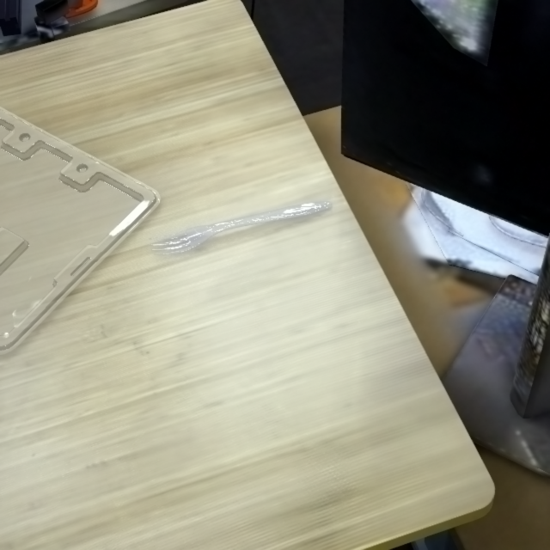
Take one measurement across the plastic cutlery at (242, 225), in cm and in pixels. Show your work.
Actual size ≈ 16.5 cm
Opposite edges: (164, 245), (330, 204)
Size in the image = √((330 - 164)² + (245 - 204)²) = 171 px
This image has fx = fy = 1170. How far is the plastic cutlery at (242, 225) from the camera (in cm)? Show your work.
Distance = focal length × actual size / size in the image = 1170 × 16.5 / 171 = 112.9 cm
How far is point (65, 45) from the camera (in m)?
1.29
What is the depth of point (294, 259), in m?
1.09
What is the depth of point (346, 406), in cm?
99.2
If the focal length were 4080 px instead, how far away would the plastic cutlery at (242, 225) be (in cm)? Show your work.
Distance = focal length × actual size / size in the image = 4080 × 16.5 / 171 = 393.7 cm
